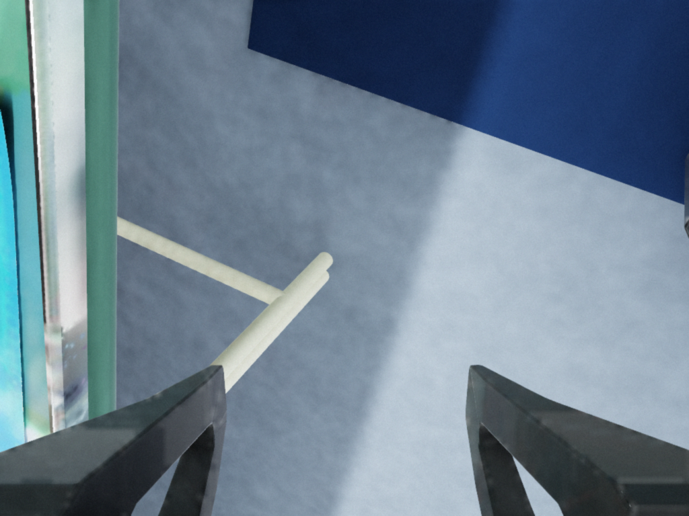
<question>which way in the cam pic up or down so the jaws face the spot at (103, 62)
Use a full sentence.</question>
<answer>The gripper, to aim squarely at the spot at (103, 62), must move in the image up.</answer>
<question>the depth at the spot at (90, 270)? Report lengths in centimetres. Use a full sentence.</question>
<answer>From where the picture was taken, the spot at (90, 270) is about 33.4 centimeters away.</answer>
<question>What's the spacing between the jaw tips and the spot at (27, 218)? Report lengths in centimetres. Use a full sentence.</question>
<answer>The Euclidean distance from the gripper fingertips to the spot at (27, 218) is 20.0 centimeters.</answer>
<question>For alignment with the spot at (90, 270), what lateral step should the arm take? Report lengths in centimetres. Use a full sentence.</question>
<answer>To line the gripper up with the spot at (90, 270), it needs to move 12.5 centimeters to the left.</answer>
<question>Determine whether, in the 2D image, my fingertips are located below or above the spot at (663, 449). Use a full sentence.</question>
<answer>The fingertips appear above the spot at (663, 449) in the 2D image.</answer>
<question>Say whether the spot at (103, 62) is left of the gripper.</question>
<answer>Yes</answer>
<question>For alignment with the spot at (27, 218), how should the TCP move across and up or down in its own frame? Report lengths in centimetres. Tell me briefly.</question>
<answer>Move 13.7 centimeters to the left and 1.1 centimeters down.</answer>
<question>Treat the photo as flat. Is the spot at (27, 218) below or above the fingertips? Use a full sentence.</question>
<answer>The spot at (27, 218) appears above the fingertips in the photo.</answer>
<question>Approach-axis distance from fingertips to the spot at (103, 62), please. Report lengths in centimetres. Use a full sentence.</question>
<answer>Moving straight along its axis, the tool tip reaches the level of the spot at (103, 62) after 15.9 centimeters.</answer>
